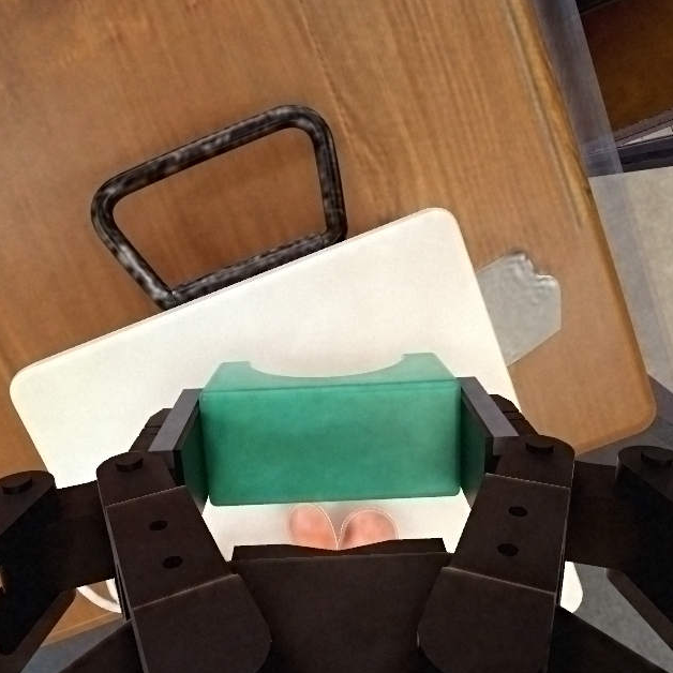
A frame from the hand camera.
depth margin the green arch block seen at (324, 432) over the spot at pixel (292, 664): 7.1 centimeters
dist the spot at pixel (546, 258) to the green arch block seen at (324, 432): 18.6 centimeters
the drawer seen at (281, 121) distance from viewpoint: 22.9 centimeters
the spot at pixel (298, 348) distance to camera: 18.3 centimeters
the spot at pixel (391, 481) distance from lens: 14.0 centimeters
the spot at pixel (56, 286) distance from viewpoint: 27.7 centimeters
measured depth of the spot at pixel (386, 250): 17.8 centimeters
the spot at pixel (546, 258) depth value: 28.2 centimeters
